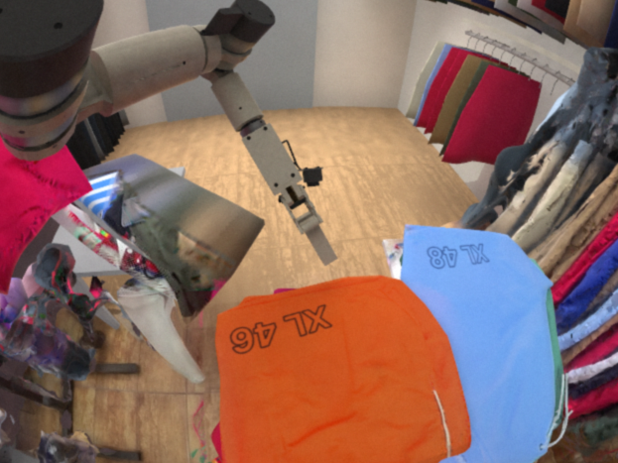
the dark bent panel at 155,211 depth value (mm)	605
the light blue shorts at 512,330 depth value (mm)	352
pixel 305,39 depth value (mm)	1720
pixel 210,241 depth value (mm)	580
pixel 250,433 depth value (mm)	267
